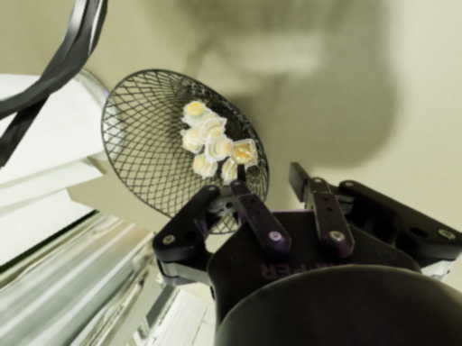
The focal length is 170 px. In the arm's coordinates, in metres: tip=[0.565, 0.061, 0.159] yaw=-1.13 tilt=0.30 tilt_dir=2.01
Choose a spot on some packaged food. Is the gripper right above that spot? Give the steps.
Packaged food: at (212, 154)
Spot straight below the gripper: (275, 145)
Offset right in the image ≈ -0.082 m
Offset up in the image ≈ -0.005 m
Image right, in the arm's axes = (cos(yaw), sin(yaw)) = (cos(-1.13), sin(-1.13)) = (0.427, -0.904)
Image up, in the arm's axes = (-sin(yaw), cos(yaw)) = (0.904, 0.427)
Move = offset right × image right + offset up × image up = -0.082 × (0.427, -0.904) + (-0.005) × (0.904, 0.427) = (-0.040, 0.072) m
Goal = tip + move = (0.565, 0.061) + (-0.040, 0.072) = (0.525, 0.133) m
Distance to move = √((-0.040)² + 0.072²) = 0.082 m
Lined up (within 0.02 m)? 0.082 ≥ 0.02, so no
